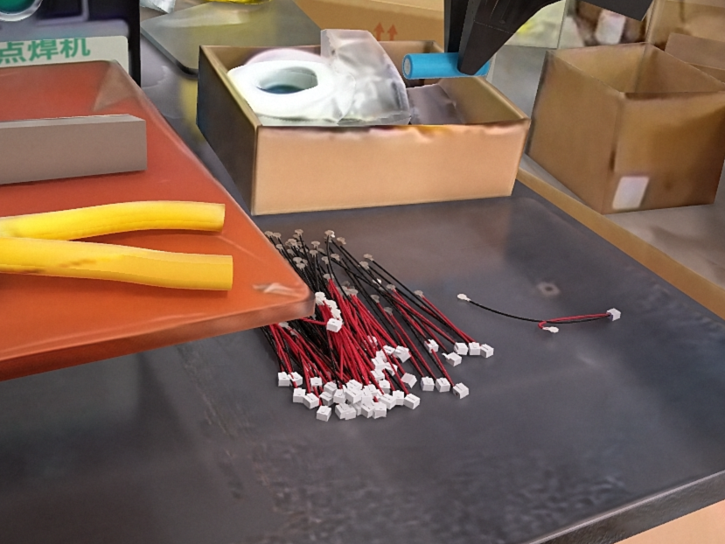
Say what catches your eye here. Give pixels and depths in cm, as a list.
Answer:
- tall open carton (614, 110): 213.9 cm

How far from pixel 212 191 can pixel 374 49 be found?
13.30 inches

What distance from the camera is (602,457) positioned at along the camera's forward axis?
1.334 feet

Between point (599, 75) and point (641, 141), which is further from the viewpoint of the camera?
point (599, 75)

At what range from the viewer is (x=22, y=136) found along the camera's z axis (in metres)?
0.31

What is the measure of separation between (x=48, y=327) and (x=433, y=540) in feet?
0.55

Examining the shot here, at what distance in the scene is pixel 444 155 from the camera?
574 mm

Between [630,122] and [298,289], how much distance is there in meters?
1.99

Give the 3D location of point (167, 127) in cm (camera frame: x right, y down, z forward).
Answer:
(-7.1, -5.3, 36.9)

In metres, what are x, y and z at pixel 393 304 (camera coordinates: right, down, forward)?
(0.015, 0.016, 0.488)

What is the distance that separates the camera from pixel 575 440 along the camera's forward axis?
41.5cm

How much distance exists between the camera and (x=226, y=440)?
0.39m

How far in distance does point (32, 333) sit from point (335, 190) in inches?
12.75

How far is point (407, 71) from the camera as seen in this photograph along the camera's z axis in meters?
0.58

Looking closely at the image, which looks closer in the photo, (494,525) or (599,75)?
(494,525)

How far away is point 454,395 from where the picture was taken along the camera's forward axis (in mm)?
433

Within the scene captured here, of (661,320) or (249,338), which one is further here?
(661,320)

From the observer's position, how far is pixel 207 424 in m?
0.40
